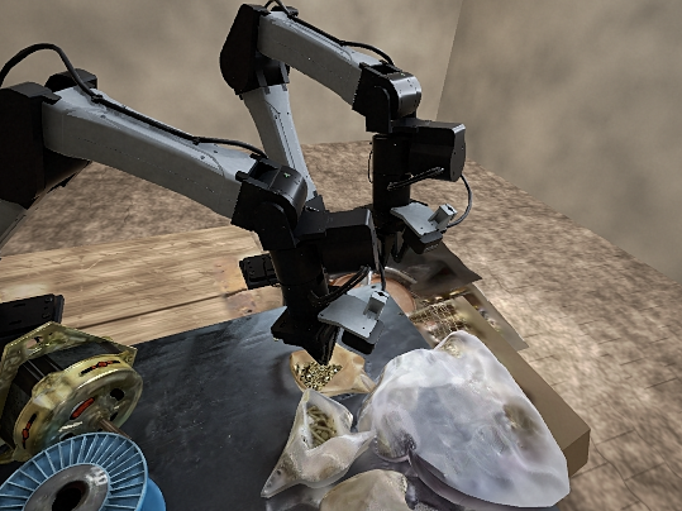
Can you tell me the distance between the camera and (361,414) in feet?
1.64

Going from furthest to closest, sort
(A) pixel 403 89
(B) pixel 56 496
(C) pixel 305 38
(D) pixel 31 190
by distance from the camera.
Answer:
(C) pixel 305 38, (A) pixel 403 89, (D) pixel 31 190, (B) pixel 56 496

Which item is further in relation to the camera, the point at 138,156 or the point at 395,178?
the point at 395,178

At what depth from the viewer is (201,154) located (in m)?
0.37

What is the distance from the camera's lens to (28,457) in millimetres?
419

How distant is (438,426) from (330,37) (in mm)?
520

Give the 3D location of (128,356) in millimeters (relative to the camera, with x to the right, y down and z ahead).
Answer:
(-263, 125, 481)

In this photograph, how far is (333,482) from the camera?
438 millimetres

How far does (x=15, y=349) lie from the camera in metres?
0.40

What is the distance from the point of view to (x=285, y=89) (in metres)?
0.62

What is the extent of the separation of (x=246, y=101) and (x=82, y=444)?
1.649 feet

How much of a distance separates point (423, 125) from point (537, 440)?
41.5 cm

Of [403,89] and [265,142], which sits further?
[265,142]

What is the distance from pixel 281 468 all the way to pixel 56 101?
423 mm

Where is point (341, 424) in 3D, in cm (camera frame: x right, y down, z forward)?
(0.1, 20.8, 45.9)

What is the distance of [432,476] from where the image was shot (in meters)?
0.41

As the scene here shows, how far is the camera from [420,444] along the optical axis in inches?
17.24

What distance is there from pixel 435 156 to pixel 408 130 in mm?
49

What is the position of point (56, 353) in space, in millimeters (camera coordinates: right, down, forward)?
(-315, 109, 436)

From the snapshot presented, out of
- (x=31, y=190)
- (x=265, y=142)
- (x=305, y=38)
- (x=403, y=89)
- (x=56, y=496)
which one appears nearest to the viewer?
(x=56, y=496)

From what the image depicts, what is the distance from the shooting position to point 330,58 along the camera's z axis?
0.49 meters

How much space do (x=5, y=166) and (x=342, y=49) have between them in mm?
387
